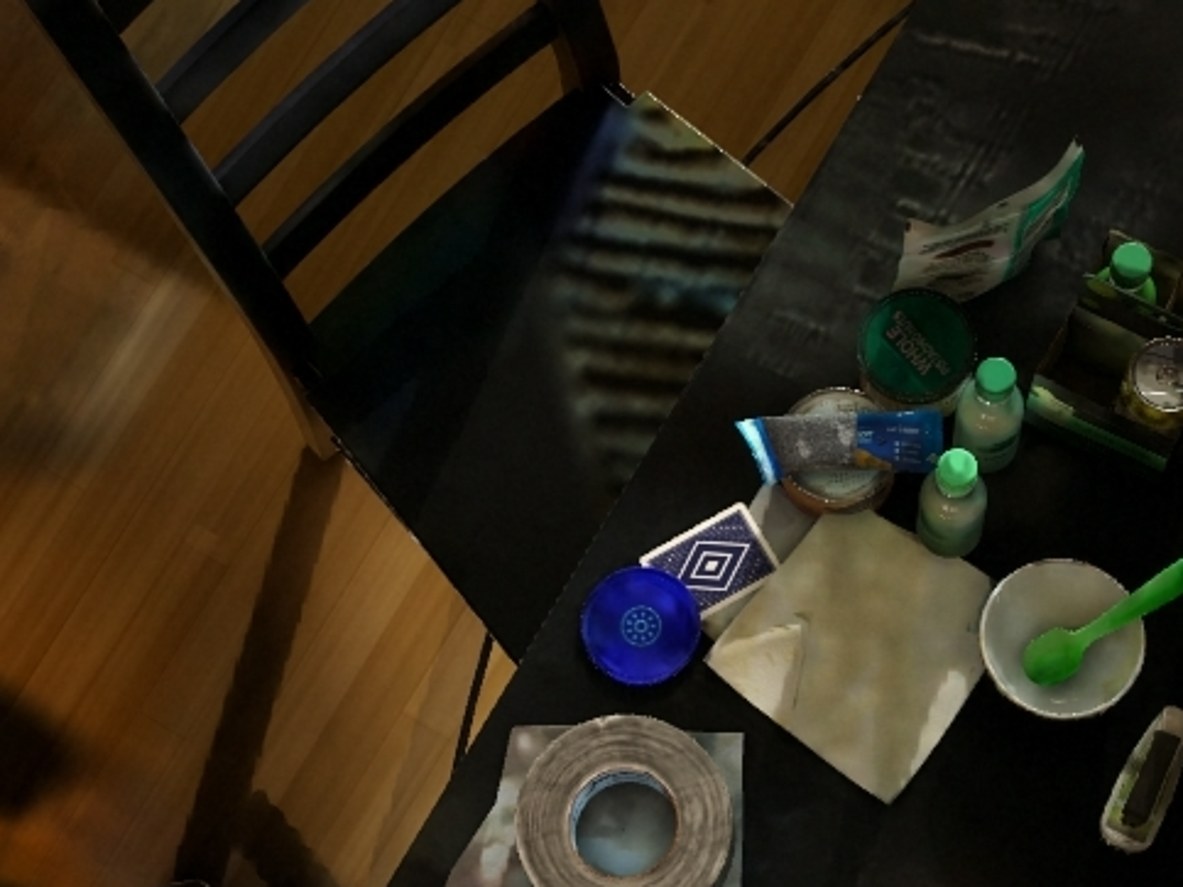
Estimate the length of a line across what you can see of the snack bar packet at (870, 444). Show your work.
Real span: about 13.7 cm
Edges: (751, 451), (942, 441)
Apparent span = sqrt((942 - 751)^2 + (451 - 441)^2) = 191 px
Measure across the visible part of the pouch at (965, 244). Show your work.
Real span: about 14.1 cm
Edges: (896, 279), (1074, 191)
Apparent span = sqrt((1074 - 896)^2 + (279 - 191)^2) = 199 px
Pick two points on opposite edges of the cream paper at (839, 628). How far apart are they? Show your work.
Real span: about 16.9 cm
Edges: (777, 722), (905, 529)
Apparent span = sqrt((905 - 777)^2 + (722 - 529)^2) = 232 px
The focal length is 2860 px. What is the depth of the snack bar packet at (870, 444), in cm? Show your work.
Depth = focal length * real span / apparent span = 2860 * 13.7 / 191 = 205.1 cm
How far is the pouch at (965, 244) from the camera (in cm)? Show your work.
Depth = focal length * real span / apparent span = 2860 * 14.1 / 199 = 202.6 cm
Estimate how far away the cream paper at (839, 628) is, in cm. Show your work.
Depth = focal length * real span / apparent span = 2860 * 16.9 / 232 = 208.3 cm
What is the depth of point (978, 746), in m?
2.046
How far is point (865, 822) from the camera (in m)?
2.040
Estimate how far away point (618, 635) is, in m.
2.098
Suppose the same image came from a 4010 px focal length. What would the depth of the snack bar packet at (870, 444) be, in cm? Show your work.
Depth = focal length * real span / apparent span = 4010 * 13.7 / 191 = 287.6 cm
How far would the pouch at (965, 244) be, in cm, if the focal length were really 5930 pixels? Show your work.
Depth = focal length * real span / apparent span = 5930 * 14.1 / 199 = 420.2 cm
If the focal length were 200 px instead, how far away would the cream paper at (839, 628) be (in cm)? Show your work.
Depth = focal length * real span / apparent span = 200 * 16.9 / 232 = 14.6 cm
